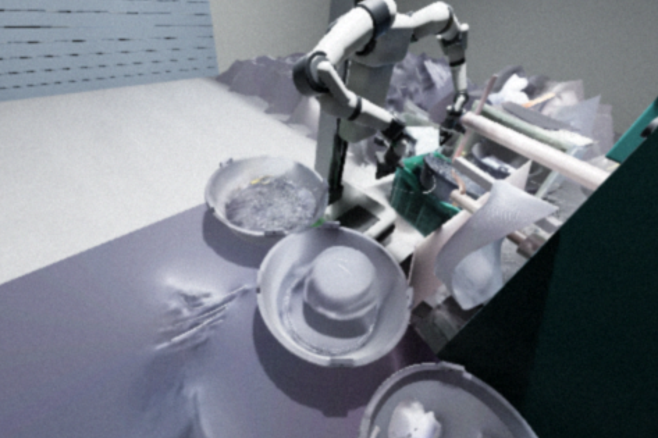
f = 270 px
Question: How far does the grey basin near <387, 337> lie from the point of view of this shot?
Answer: ~65.1 cm.

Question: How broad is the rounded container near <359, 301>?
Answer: ~20.9 cm.

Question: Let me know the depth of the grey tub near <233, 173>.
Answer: ~97.9 cm.

